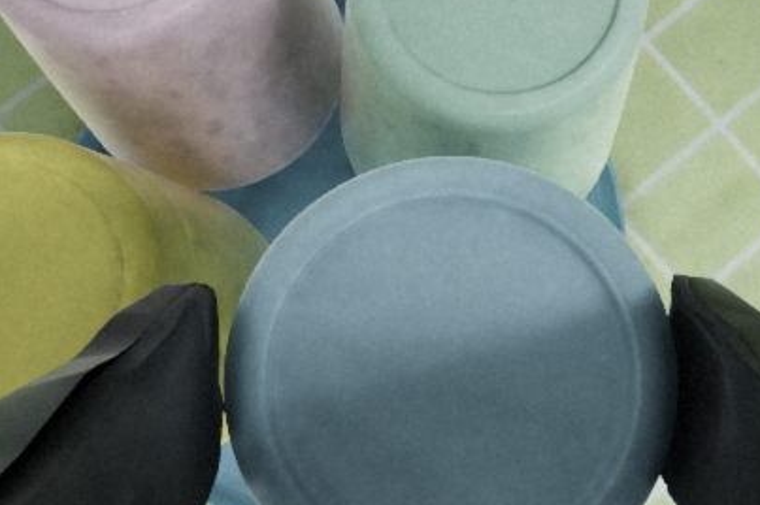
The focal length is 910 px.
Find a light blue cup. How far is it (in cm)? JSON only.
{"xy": [432, 402], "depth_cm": 11.1}
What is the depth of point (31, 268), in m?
0.161
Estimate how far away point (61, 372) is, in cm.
8.9
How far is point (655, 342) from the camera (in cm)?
11.0
